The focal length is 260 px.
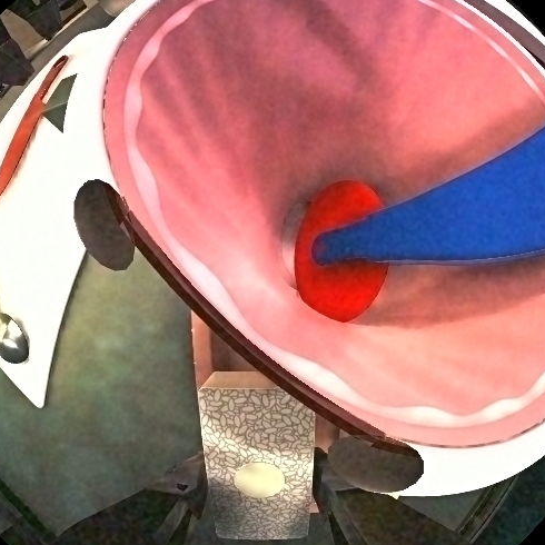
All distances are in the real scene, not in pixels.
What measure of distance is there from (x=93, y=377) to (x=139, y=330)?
4.7 centimetres

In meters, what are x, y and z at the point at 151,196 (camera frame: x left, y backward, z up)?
(0.011, -0.020, 0.007)

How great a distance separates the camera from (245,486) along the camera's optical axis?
0.211 feet

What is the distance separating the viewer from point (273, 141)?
0.085 metres

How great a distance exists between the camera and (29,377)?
10.9 centimetres

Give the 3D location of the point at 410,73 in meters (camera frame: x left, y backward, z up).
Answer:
(-0.045, -0.057, 0.064)

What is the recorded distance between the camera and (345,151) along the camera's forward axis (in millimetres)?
101

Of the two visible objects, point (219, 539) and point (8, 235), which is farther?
point (8, 235)

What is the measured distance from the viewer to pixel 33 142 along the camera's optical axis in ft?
0.443

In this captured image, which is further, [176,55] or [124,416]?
[124,416]

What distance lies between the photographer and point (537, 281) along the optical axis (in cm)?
3.7

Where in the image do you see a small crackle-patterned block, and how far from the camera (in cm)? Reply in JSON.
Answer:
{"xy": [263, 468], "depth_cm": 6.6}

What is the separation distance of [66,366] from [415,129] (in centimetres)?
22.0

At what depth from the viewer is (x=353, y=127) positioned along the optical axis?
8.7cm

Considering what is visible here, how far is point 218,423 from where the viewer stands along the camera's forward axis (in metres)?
0.068

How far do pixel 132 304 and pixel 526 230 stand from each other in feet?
0.519

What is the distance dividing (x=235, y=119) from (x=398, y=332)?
0.247 feet

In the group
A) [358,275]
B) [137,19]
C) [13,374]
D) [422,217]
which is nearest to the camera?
[137,19]
